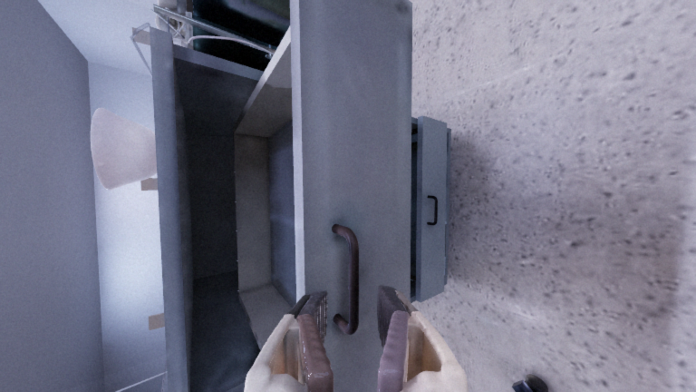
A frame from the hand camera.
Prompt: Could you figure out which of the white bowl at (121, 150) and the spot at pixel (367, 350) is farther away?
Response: white bowl at (121, 150)

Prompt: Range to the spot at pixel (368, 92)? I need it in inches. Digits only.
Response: 8.1

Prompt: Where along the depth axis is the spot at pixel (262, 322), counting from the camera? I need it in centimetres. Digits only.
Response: 49.2

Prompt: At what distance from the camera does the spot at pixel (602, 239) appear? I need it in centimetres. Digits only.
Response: 52.3

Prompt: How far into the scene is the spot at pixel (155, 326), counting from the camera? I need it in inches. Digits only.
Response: 32.3

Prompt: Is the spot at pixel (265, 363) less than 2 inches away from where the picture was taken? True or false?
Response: False.

